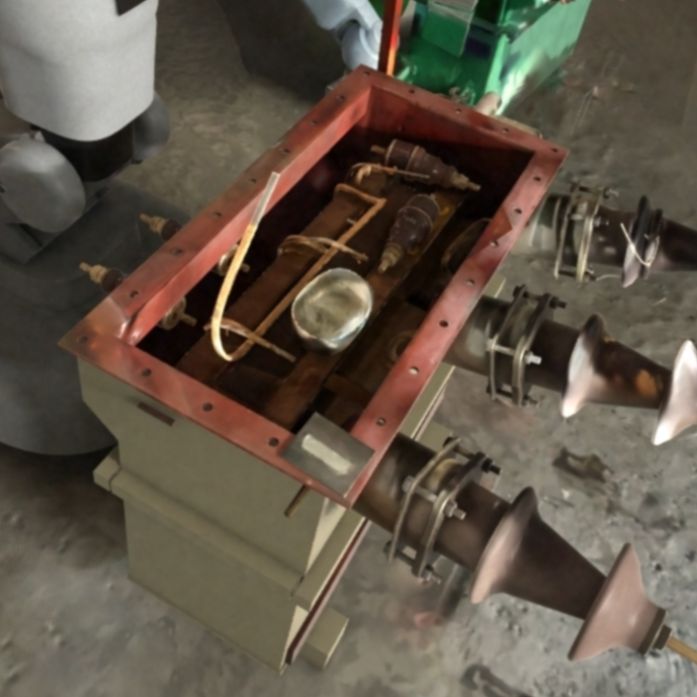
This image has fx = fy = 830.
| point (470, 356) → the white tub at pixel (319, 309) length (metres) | 0.196 |
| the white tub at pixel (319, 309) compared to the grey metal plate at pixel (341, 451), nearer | grey metal plate |
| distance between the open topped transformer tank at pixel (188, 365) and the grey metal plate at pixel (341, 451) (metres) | 0.250 |
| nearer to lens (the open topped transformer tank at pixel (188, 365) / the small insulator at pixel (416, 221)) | open topped transformer tank |
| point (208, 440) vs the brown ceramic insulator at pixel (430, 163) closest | point (208, 440) |
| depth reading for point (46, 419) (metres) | 1.366 |
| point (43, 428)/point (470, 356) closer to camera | point (470, 356) |
